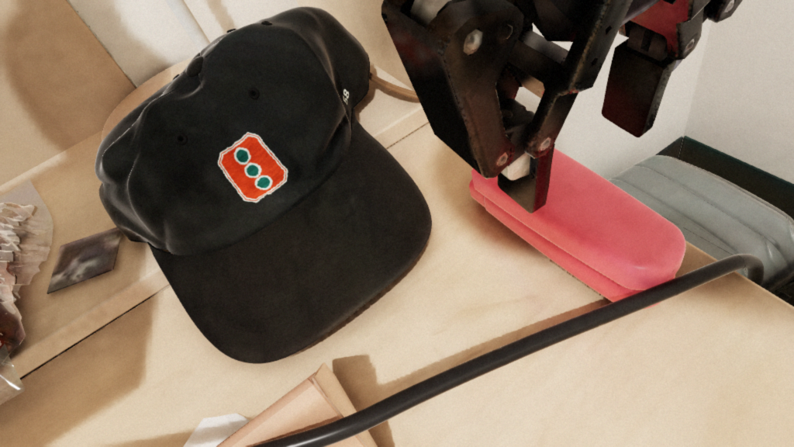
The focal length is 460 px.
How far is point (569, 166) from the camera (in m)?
0.231
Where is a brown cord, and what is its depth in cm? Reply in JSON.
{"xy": [375, 77], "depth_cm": 35.5}
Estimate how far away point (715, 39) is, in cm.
94.3
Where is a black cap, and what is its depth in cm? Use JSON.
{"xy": [228, 186], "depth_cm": 26.7}
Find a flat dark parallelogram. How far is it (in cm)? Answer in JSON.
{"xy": [73, 258], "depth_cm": 32.8}
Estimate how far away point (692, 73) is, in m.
1.003
